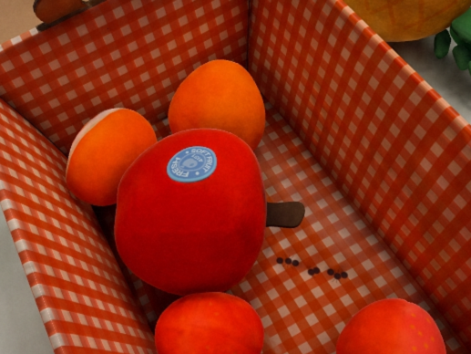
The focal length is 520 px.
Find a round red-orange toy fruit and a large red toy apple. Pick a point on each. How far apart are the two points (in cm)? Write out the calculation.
Round red-orange toy fruit: pixel (209, 336), depth ≈ 22.2 cm
Large red toy apple: pixel (191, 190), depth ≈ 22.5 cm
Offset across the image ≈ 6.3 cm
Depth offset = 22.5 - 22.2 = 0.3 cm
Total distance = sqrt(offset across the image^2 + depth offset^2) = sqrt(6.3^2 + 0.3^2) = 6.3 cm
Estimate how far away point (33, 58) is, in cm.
27.0
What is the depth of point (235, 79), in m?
0.281
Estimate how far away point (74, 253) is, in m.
0.240
